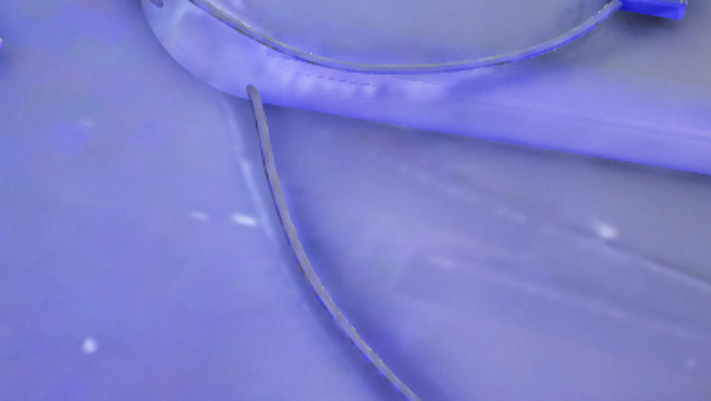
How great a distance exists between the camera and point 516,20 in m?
0.853

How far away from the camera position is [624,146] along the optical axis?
2.786 ft

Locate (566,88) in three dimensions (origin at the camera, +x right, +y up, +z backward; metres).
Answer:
(0.051, 0.027, -0.847)

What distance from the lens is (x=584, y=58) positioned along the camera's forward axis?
2.781 feet

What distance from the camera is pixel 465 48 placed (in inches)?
33.45

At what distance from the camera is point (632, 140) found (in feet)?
2.783

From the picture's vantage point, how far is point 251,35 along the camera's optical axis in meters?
0.850

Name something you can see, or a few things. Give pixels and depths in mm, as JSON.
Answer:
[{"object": "thin cable", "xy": [594, 22], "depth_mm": 845}]

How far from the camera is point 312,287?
2.731 ft

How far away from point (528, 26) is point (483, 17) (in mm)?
11

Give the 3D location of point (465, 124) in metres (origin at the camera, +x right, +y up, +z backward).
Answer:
(0.027, 0.018, -0.854)

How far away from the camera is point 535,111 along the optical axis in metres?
0.850

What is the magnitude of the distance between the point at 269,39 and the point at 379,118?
0.034m

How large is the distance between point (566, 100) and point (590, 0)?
2.6 cm
